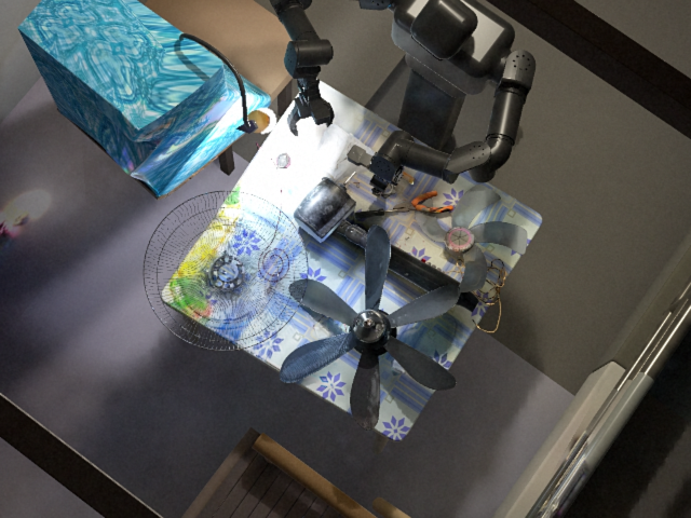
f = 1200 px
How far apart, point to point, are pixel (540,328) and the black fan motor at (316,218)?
1.21 m

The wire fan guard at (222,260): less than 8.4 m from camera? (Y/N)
Y

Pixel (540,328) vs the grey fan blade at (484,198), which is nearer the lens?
The grey fan blade at (484,198)

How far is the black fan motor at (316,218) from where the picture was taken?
3.69 m

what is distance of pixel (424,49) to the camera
3.39 m

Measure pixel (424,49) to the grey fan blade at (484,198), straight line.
0.65 m

